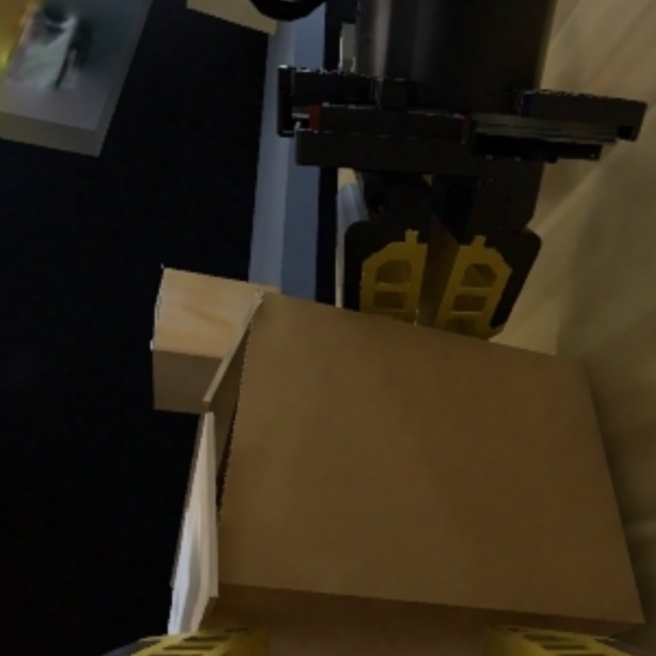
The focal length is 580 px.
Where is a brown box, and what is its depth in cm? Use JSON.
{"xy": [397, 460], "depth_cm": 16.7}
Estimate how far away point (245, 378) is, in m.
0.17
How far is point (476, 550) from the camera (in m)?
0.16
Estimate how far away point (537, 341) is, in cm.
24.6
